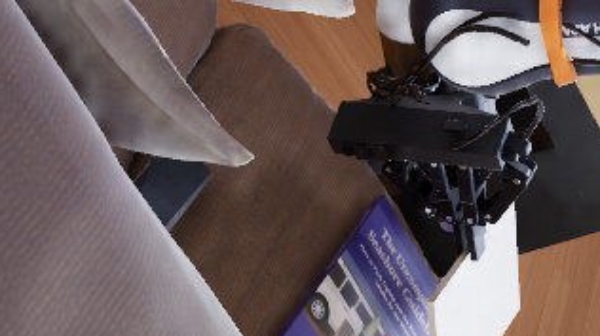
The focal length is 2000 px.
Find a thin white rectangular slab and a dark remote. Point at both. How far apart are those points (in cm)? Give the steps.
Thin white rectangular slab: pixel (471, 291), depth ~ 169.2 cm
Dark remote: pixel (190, 175), depth ~ 159.6 cm
Offset across the image ~ 24.2 cm
Depth offset = 169.2 - 159.6 = 9.6 cm
Distance = sqrt(offset across the image**2 + depth offset**2) = sqrt(24.2**2 + 9.6**2) = 26.0 cm
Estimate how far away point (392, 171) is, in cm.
164.3
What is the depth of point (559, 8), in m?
1.353
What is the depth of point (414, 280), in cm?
180.3
